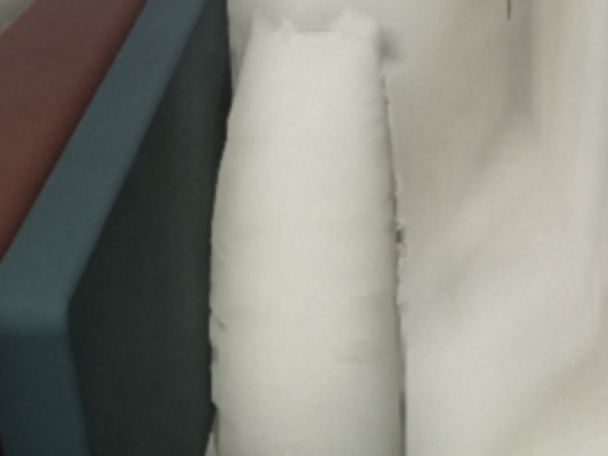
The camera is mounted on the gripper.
Which is closer to where the photo was taken from, the point at column 125, row 83 or the point at column 408, row 127? Use a full sentence.
Of the point at column 125, row 83 and the point at column 408, row 127, nearest the camera position is the point at column 125, row 83.
what is distance of the point at column 87, row 276 to the camera
I need it in centimetres. A rough figure will do. Use a full sentence.
The point at column 87, row 276 has a depth from the camera of 6cm.
Let me know the depth of the point at column 471, row 47. I need it in centimetres. A rough figure will do. Use a full sentence.
The range from the camera to the point at column 471, row 47 is 10cm.
Hey, which is nearer the camera, the point at column 230, row 74 or the point at column 163, row 116? Use a full sentence.
For the point at column 230, row 74 versus the point at column 163, row 116, closer to the camera is the point at column 163, row 116.
What's the distance to the point at column 471, row 252 from the camera position in centimetres? A rough figure will do. Use a full sentence.
The range from the camera to the point at column 471, row 252 is 10cm.
Work out how far the point at column 163, row 116 is from the point at column 471, row 47. I need it in centimetres. A rough figure will do. Reply in plain English.
Straight-line distance, the point at column 163, row 116 to the point at column 471, row 47: 3cm.
